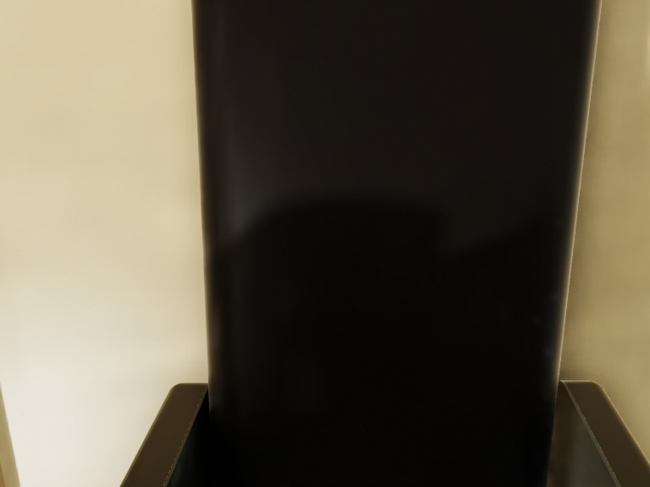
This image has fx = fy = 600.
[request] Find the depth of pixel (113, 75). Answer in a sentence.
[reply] The camera sees pixel (113, 75) at a depth of 11.1 centimetres.
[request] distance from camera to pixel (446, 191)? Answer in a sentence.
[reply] Along the camera's viewing axis, pixel (446, 191) is 7.7 centimetres out.
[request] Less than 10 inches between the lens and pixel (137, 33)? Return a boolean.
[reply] true
